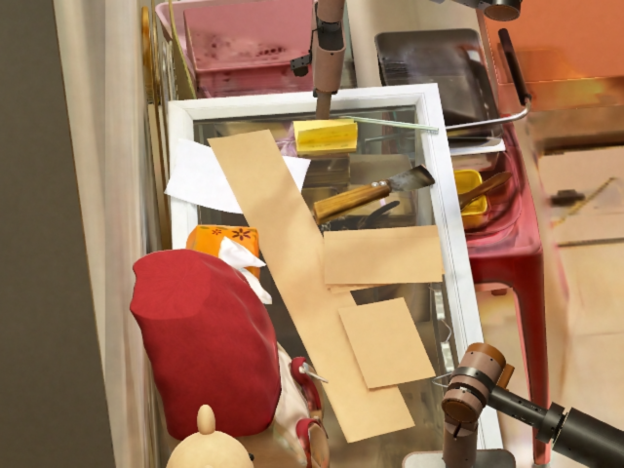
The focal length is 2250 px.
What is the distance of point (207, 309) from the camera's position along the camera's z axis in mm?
3045

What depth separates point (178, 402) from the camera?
10.024 ft

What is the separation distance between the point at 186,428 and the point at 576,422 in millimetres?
568

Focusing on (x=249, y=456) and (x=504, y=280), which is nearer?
(x=249, y=456)

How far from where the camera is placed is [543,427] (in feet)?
9.240

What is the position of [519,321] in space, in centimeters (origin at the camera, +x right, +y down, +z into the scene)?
(41.1, 17.3, 447.3)

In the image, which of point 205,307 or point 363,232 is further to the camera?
point 363,232

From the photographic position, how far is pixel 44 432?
8.656 feet

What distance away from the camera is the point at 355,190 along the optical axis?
12.291ft

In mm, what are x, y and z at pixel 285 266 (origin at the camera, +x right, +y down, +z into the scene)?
(-43, 53, 3637)

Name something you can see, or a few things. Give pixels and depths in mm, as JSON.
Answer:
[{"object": "long flat tan strip", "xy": [253, 175], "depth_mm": 3815}, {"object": "flat tan rectangular sheet", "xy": [397, 337], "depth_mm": 3498}, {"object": "dark grey pan", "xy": [476, 101], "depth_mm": 4708}, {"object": "white paper sheet", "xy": [193, 175], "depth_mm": 3800}]

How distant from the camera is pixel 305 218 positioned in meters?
3.724

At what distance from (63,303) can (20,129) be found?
249 mm

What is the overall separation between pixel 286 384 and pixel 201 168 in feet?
2.286

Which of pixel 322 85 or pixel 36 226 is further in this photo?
pixel 322 85

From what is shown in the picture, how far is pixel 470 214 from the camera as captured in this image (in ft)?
14.346

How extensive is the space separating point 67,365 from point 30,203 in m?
0.243

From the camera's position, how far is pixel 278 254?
3659 millimetres
